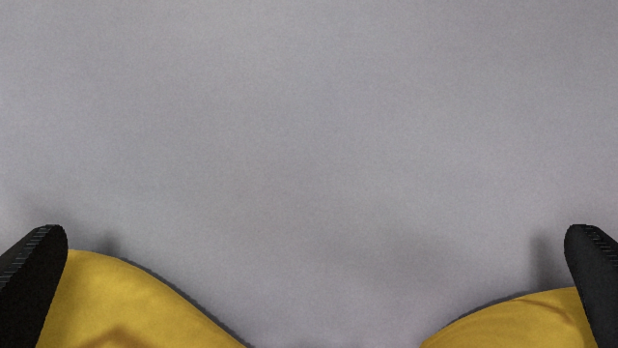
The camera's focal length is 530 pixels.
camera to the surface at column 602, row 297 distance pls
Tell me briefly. About 7.9 cm.
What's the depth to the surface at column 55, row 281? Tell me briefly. Looks like 8.7 cm.
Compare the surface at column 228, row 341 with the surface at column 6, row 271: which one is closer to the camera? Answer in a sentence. It looks like the surface at column 6, row 271 is nearer.
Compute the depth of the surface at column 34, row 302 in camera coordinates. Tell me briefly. Maybe 8.0 cm.
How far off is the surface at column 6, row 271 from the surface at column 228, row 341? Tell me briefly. Estimated: 4.3 cm.
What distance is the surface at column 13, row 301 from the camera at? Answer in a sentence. Its depth is about 7.4 cm.
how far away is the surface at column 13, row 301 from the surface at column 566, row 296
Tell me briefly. Straight line: 9.2 cm.
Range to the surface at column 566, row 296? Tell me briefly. Roughly 9.7 cm.
